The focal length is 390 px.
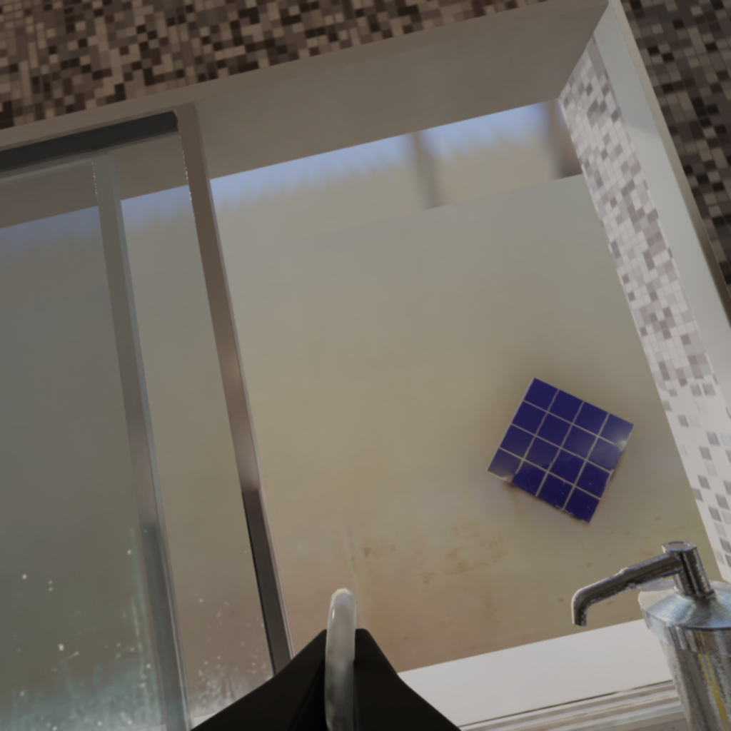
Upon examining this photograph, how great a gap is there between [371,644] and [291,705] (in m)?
0.031

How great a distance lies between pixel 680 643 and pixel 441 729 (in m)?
0.347

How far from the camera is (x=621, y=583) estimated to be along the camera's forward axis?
11.31 inches

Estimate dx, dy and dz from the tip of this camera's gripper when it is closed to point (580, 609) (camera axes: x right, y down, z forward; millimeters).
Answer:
(159, 106, 187)

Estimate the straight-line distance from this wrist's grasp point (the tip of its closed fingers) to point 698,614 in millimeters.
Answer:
318

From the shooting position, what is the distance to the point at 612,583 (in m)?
0.288

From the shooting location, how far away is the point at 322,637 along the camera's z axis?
0.085 m

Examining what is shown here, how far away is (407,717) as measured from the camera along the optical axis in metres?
0.050

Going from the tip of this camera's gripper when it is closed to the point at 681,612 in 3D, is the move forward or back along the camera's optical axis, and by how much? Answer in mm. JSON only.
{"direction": "forward", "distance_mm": 188}

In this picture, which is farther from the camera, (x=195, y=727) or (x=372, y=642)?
(x=372, y=642)

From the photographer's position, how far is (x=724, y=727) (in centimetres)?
26.5

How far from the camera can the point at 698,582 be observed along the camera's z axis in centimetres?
28.6

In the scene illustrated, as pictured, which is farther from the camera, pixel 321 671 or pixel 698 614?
pixel 698 614

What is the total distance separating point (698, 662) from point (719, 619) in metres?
0.035

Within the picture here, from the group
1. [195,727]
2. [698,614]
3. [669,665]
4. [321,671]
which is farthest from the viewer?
[669,665]

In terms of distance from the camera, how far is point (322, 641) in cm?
8.2

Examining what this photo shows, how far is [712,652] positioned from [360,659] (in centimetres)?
33.3

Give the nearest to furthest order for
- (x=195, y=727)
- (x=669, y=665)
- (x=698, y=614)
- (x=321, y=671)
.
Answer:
(x=195, y=727) → (x=321, y=671) → (x=698, y=614) → (x=669, y=665)

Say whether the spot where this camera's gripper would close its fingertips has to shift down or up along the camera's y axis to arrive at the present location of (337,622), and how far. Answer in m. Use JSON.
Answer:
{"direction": "up", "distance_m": 0.021}

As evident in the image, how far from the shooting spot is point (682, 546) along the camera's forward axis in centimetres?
29.8

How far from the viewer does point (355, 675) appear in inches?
2.51

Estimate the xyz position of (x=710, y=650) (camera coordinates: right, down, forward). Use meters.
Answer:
(0.232, 0.192, 0.263)

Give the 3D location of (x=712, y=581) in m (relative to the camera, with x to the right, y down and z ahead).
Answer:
(0.277, 0.172, 0.312)

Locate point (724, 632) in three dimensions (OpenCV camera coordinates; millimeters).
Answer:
(239, 177, 261)

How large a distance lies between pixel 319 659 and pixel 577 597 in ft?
0.958

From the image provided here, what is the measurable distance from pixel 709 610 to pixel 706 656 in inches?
1.15
